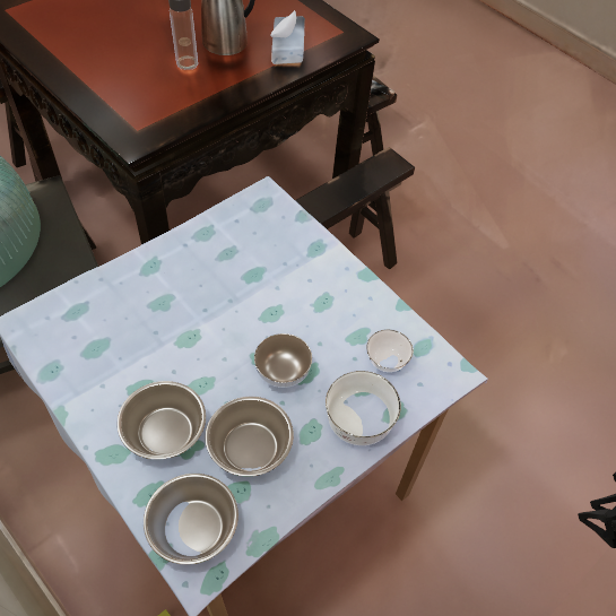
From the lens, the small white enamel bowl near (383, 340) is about 1.59 meters away.
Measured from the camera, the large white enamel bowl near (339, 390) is 1.50 meters away.
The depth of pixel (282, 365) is 1.55 meters.
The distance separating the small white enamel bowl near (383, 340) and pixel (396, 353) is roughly 0.04 meters.
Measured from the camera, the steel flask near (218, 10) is 2.10 meters away.
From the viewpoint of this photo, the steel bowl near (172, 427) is 1.46 meters away.
